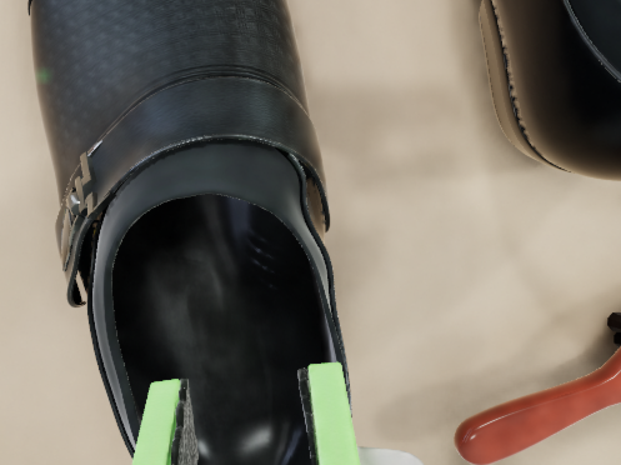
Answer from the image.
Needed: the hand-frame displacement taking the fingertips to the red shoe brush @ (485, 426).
8.8 centimeters to the right, then 6.7 centimeters down, then 7.8 centimeters forward.

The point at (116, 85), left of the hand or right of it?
Left.

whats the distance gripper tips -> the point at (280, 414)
9.2 centimeters.

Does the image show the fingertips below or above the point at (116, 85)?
Below.

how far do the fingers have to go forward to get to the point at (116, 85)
7.2 centimeters.

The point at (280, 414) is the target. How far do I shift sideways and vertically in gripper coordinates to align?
1.1 centimeters to the right, then 5.7 centimeters down.

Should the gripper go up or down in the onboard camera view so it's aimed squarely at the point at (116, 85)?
Up.

